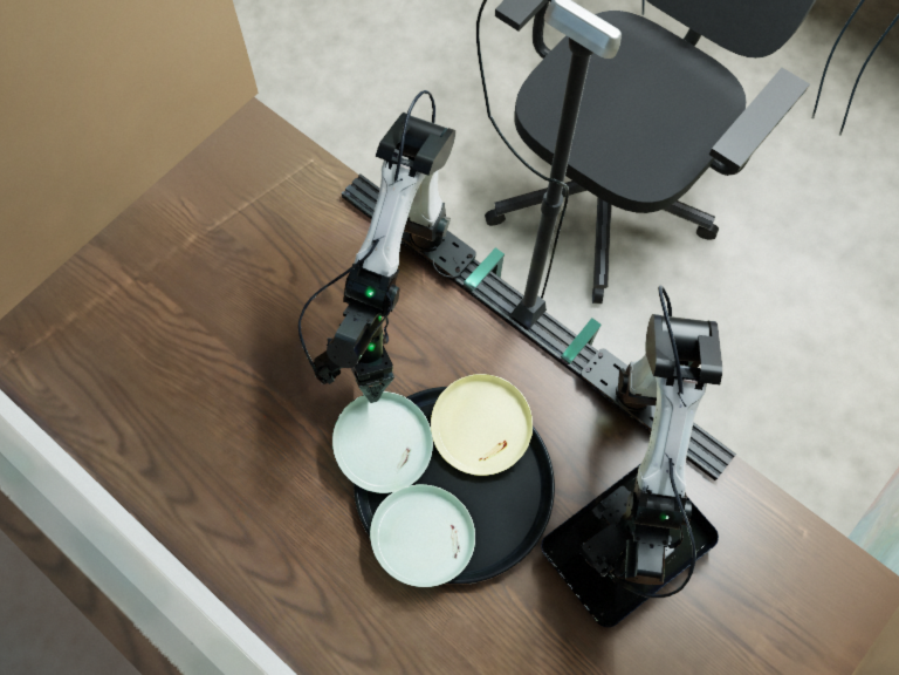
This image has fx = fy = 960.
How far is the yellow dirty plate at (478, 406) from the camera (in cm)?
175.8
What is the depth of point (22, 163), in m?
1.67
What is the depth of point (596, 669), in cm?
162.6
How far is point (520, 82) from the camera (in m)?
2.92
